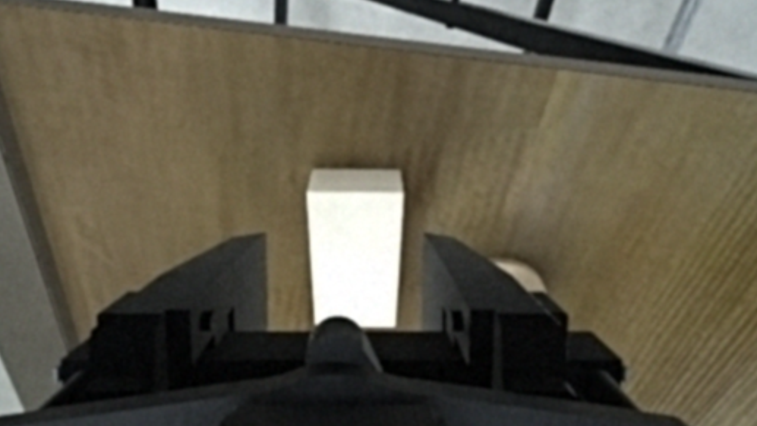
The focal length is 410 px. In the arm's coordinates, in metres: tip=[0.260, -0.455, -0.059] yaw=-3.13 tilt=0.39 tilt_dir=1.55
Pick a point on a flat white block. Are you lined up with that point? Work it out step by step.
Flat white block: pixel (350, 201)
Spot straight below the gripper: (352, 240)
Gap right in the picture ~ 0.000 m
Gap up in the picture ~ 0.015 m
Picture right, in the arm's axes = (cos(yaw), sin(yaw)) = (cos(-3.13), sin(-3.13)) = (-1.000, -0.012)
Picture up, in the arm's axes = (-sin(yaw), cos(yaw)) = (0.012, -1.000)
Move = gap right * picture right + gap up * picture up = 0.000 * (-1.000, -0.012) + 0.015 * (0.012, -1.000) = (0.000, -0.015) m
Target = tip + move = (0.260, -0.455) + (0.000, -0.015) = (0.260, -0.470) m
Length of the move = sqrt(0.000**2 + (-0.015)**2) = 0.015 m
Lined up (within 0.02 m)? 0.015 < 0.02, so yes
